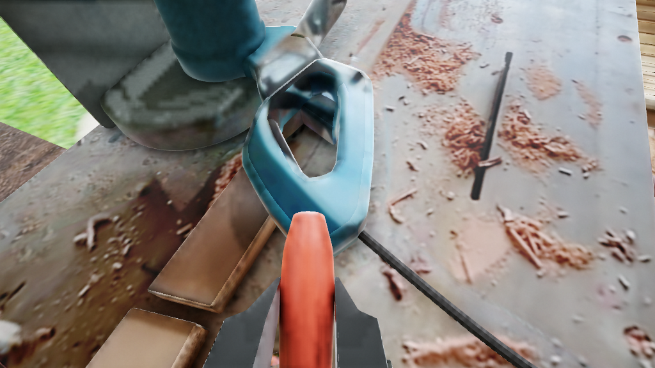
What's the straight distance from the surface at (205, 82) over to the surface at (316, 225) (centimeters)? 24.8 cm
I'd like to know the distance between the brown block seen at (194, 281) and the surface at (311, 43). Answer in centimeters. 23.7 cm
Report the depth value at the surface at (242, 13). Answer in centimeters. 27.7 cm
